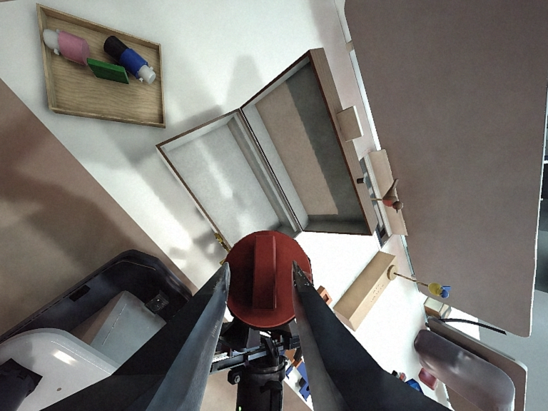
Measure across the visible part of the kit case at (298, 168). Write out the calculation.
Real size ≈ 28.1 cm
Edges: (209, 224), (362, 129)
Apparent size = √((362 - 209)² + (224 - 129)²) = 180 px
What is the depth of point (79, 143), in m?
0.28
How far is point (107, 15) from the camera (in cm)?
28.2
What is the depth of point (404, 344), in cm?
92.7
